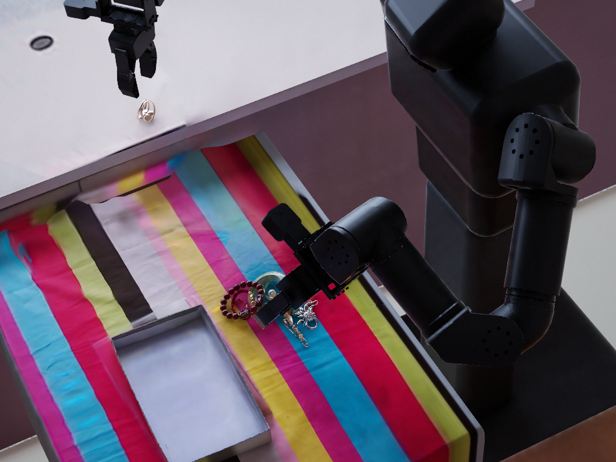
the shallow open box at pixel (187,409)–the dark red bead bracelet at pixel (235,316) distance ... 20 cm.
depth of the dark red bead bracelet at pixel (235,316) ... 252 cm.
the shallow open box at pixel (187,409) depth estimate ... 241 cm.
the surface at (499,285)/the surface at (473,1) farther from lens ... The surface at (499,285).
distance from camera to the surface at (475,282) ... 258 cm.
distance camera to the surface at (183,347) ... 250 cm.
